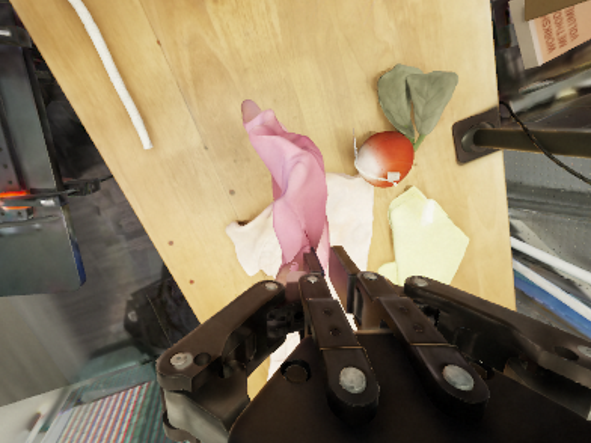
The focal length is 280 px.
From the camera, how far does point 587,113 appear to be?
1167 mm

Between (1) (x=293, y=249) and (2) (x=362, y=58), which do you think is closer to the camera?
(1) (x=293, y=249)

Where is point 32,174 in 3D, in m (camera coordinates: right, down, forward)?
(-0.426, -0.077, 0.412)

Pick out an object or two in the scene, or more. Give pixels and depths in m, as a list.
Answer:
- white rope (139, 125): 0.366 m
- pink shirt (290, 223): 0.164 m
- round red toy (376, 160): 0.403 m

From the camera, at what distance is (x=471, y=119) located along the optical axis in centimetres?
48.1

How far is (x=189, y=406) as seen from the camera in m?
0.073

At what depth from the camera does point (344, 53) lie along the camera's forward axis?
0.410 metres

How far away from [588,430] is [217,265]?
45.5cm

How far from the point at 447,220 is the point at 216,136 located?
41.3 cm

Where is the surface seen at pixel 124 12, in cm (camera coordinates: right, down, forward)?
(-21.8, -26.4, 33.4)

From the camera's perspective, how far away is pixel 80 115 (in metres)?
0.358

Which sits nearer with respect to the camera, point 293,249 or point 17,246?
point 293,249

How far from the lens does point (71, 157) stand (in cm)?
111.6

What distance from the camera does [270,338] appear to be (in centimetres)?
11.9

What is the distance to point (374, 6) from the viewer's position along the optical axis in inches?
15.73

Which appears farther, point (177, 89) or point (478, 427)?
point (177, 89)

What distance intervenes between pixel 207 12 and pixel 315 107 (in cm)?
18.9

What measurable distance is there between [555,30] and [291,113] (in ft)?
2.756
